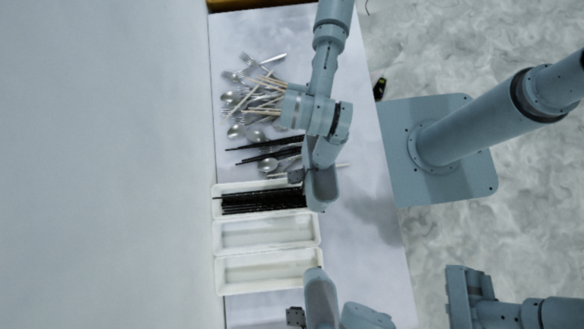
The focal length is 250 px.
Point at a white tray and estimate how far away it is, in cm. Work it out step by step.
Pixel: (240, 240)
Endpoints: (212, 238), (319, 227)
Size in the image = sqrt((319 - 212)^2 + (238 - 227)^2) = 108 px
Physical size ≈ 27.7 cm
Distance = focal length * physical size / size in the image = 250 * 27.7 / 108 = 64.1 cm
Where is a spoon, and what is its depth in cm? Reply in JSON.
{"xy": [237, 132], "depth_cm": 75.2}
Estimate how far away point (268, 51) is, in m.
0.808
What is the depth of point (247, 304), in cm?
66.1
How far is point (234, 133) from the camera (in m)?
0.750
